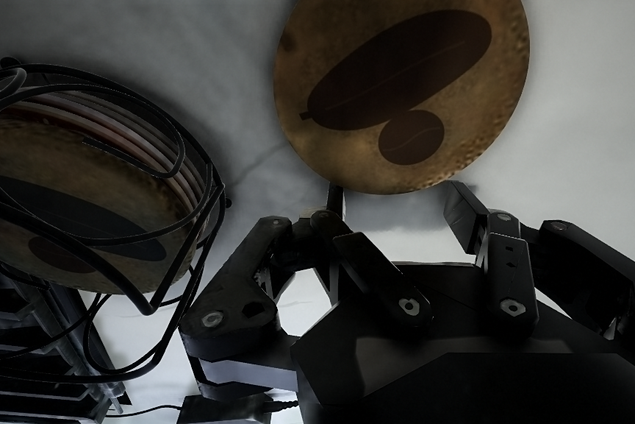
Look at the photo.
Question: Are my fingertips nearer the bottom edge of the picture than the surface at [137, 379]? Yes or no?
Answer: No

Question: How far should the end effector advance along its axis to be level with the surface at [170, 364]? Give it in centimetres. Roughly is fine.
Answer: 6 cm

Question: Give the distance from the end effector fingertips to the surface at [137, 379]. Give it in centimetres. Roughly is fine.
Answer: 40 cm

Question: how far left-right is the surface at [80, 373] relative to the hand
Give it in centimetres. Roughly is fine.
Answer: Left: 28 cm

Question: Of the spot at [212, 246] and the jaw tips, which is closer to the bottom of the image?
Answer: The spot at [212, 246]

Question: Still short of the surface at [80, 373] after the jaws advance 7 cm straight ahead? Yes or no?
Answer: No

